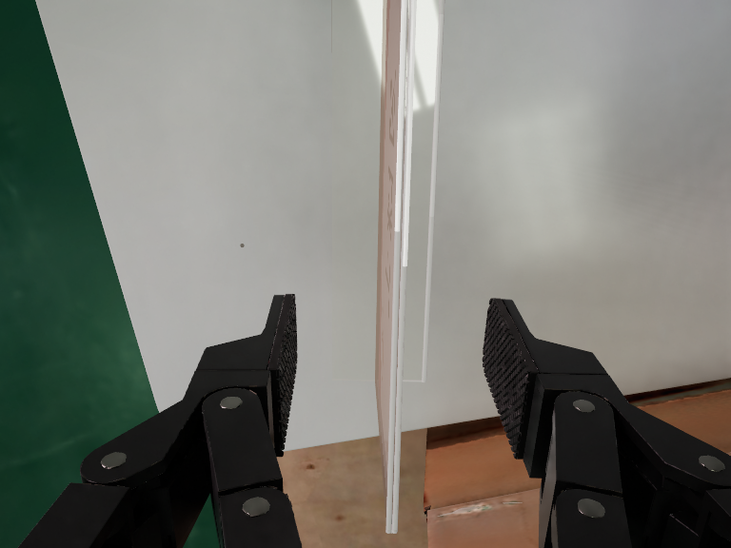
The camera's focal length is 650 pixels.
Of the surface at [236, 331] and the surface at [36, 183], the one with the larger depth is the surface at [36, 183].
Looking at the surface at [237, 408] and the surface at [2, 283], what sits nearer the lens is the surface at [237, 408].
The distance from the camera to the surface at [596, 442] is 4.3 inches.
